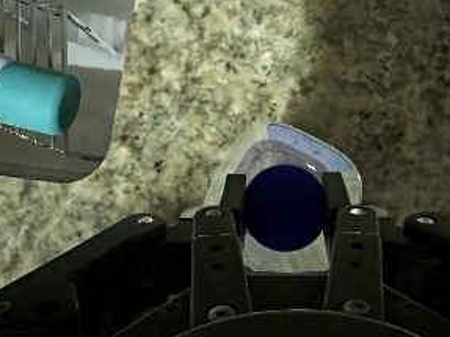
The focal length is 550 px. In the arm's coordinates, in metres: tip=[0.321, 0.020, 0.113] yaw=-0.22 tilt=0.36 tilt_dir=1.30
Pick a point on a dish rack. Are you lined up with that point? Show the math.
Dish rack: pixel (60, 11)
Spot straight below the gripper: (277, 192)
Gap right in the image ≈ -0.189 m
Gap up in the image ≈ 0.154 m
Image right, in the arm's axes = (cos(yaw), sin(yaw)) = (cos(-0.22), sin(-0.22)) = (0.976, -0.218)
Image up, in the arm's axes = (-sin(yaw), cos(yaw)) = (0.218, 0.976)
Move = gap right × image right + gap up × image up = -0.189 × (0.976, -0.218) + 0.154 × (0.218, 0.976) = (-0.151, 0.192) m
New position = tip + move = (0.321, 0.020) + (-0.151, 0.192) = (0.170, 0.212) m
Distance to move = √((-0.151)² + 0.192²) = 0.244 m
Lined up (within 0.02 m)? 0.244 ≥ 0.02, so no
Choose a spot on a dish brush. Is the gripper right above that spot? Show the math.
Dish brush: pixel (47, 107)
Spot straight below the gripper: (277, 192)
Gap right in the image ≈ -0.175 m
Gap up in the image ≈ 0.062 m
Image right, in the arm's axes = (cos(yaw), sin(yaw)) = (cos(-0.22), sin(-0.22)) = (0.976, -0.218)
Image up, in the arm's axes = (-sin(yaw), cos(yaw)) = (0.218, 0.976)
Move = gap right × image right + gap up × image up = -0.175 × (0.976, -0.218) + 0.062 × (0.218, 0.976) = (-0.157, 0.099) m
New position = tip + move = (0.321, 0.020) + (-0.157, 0.099) = (0.164, 0.119) m
Distance to move = √((-0.157)² + 0.099²) = 0.186 m
Lined up (within 0.02 m)? 0.186 ≥ 0.02, so no
